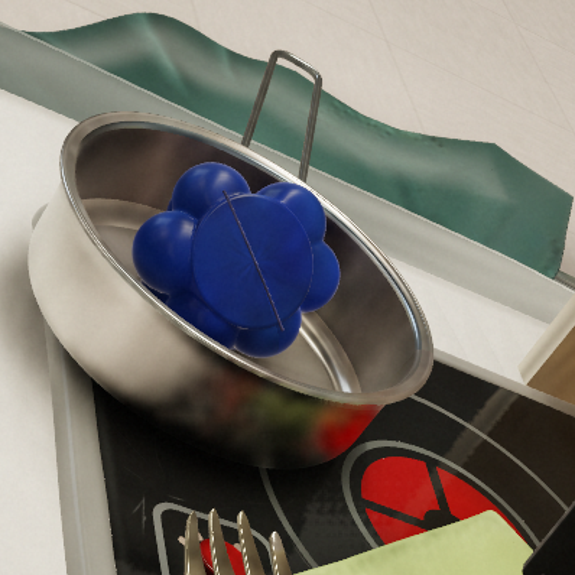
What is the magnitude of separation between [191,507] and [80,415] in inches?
1.20

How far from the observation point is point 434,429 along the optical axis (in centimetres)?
48.0

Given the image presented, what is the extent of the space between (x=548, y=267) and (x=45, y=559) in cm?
148.6

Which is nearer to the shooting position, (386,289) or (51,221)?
(51,221)

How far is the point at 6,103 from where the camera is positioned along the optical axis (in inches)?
19.65

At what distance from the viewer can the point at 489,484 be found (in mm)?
473

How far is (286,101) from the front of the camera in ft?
6.15

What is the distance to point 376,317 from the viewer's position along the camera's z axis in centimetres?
46.4

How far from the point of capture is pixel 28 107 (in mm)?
504

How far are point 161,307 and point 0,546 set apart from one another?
6.2 cm

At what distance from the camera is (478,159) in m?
2.17

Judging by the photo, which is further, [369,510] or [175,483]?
[369,510]

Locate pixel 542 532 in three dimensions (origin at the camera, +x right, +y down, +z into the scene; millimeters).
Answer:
(63, 61, 469)

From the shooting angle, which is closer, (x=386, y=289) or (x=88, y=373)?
(x=88, y=373)

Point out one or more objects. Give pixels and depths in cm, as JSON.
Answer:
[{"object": "blue bumpy ball", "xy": [269, 279], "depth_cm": 42.9}]

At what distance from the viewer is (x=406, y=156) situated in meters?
1.98

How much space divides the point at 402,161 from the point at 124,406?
150.8cm

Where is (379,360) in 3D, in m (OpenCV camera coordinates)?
(0.022, 0.018, 0.458)
